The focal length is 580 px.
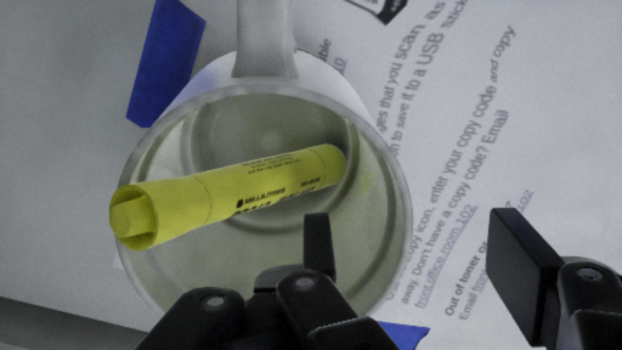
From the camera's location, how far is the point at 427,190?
0.292m

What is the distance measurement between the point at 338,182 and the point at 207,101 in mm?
111

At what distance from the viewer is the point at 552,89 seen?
0.277 metres

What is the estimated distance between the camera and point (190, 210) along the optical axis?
16.3 centimetres

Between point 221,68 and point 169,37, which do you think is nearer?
point 221,68

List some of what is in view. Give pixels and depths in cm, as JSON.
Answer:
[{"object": "yellow marker", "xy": [242, 197], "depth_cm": 18.6}]

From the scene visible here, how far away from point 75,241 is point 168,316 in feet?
0.671

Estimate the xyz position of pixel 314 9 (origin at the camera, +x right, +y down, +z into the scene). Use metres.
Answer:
(0.001, -0.075, 0.259)

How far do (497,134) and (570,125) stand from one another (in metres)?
0.036

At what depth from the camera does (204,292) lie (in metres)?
0.118

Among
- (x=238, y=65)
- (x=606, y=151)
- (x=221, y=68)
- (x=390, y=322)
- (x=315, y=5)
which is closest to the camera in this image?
(x=238, y=65)

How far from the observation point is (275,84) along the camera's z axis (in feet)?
0.509

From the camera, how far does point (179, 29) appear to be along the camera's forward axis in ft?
0.851

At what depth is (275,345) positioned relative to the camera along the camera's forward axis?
0.383ft

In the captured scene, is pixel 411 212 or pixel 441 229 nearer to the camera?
pixel 411 212

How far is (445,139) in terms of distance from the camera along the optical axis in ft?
0.929

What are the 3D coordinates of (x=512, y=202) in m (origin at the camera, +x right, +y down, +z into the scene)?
(0.104, 0.014, 0.297)

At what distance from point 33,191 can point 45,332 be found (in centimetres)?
8.3
